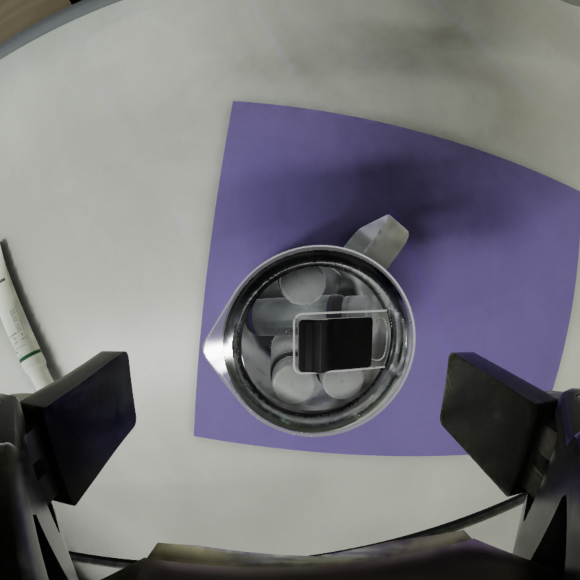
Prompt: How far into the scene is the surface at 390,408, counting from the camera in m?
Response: 0.256 m.

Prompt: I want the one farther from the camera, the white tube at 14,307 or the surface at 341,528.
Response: The surface at 341,528.

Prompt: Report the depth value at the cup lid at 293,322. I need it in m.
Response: 0.149 m.

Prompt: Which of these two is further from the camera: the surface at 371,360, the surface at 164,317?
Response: The surface at 164,317.

